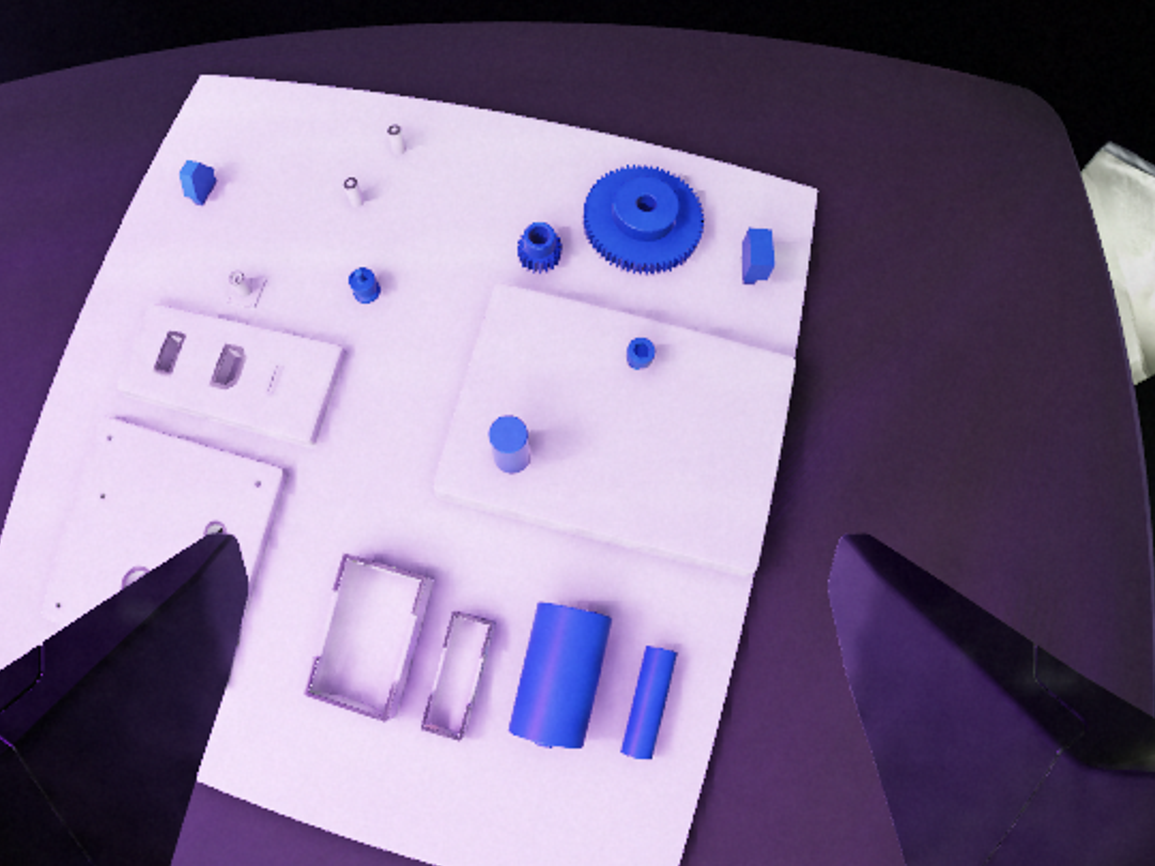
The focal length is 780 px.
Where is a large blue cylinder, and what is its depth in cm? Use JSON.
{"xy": [557, 659], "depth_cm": 30.7}
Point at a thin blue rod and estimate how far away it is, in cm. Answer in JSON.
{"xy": [655, 702], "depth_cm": 32.0}
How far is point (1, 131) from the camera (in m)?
0.42
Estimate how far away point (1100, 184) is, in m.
0.91
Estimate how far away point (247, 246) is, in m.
0.39
